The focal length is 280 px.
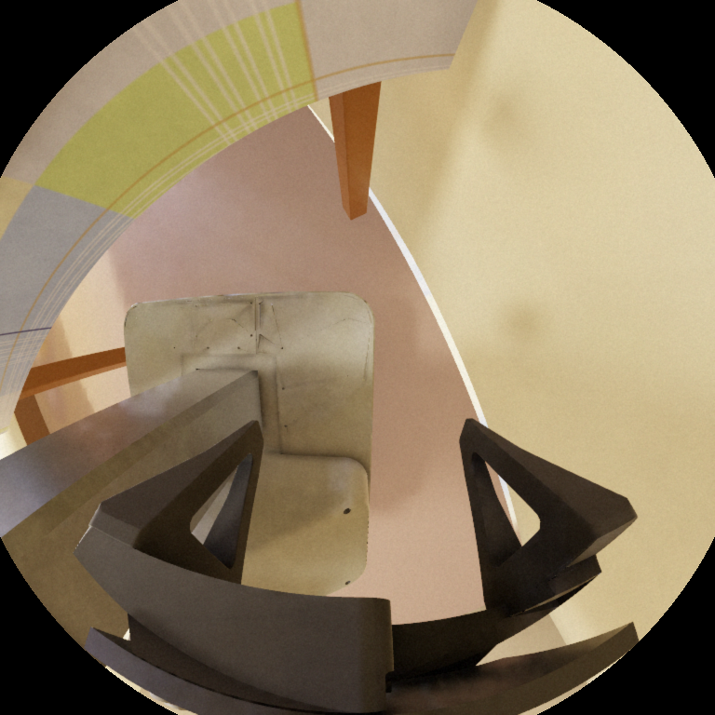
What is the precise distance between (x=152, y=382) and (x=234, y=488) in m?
0.48

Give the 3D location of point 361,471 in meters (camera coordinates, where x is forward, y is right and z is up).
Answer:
(0.433, 0.007, -0.190)

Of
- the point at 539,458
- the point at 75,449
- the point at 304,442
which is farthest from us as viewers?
the point at 304,442

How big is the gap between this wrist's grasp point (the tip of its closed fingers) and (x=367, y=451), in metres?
0.36

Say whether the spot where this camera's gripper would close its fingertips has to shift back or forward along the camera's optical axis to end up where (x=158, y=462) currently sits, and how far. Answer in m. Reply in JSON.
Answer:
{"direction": "forward", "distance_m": 0.059}

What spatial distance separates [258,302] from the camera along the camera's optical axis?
0.41 m

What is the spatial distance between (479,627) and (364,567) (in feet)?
1.42

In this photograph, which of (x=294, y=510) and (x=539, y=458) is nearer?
(x=539, y=458)

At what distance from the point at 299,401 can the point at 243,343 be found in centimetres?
13.2

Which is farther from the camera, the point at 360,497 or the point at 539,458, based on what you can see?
the point at 360,497

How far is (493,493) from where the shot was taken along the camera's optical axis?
0.294ft

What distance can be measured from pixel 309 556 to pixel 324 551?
24 mm

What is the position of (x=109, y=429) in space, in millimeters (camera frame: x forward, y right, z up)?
(165, -216, -63)

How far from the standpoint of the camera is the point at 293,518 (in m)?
0.31

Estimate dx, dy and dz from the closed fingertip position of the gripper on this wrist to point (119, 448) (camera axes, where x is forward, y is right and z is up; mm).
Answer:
(29, -177, -35)

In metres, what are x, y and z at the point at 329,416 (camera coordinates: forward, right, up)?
(0.440, -0.046, -0.096)

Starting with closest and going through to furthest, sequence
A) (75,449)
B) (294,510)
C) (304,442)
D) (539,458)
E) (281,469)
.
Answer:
(539,458) < (75,449) < (294,510) < (281,469) < (304,442)

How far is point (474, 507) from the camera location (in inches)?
3.62

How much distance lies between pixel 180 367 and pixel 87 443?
31.5 centimetres

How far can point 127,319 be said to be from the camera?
16.17 inches

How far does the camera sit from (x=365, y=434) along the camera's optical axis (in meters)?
0.45

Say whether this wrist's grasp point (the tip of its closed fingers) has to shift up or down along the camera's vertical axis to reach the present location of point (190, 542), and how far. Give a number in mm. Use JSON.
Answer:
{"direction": "down", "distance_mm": 18}

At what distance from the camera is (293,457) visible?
17.41 inches

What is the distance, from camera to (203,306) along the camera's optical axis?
41.1 cm

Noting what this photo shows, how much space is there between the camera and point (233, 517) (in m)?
0.09

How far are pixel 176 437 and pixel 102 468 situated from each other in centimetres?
8.6

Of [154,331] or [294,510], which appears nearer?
[294,510]
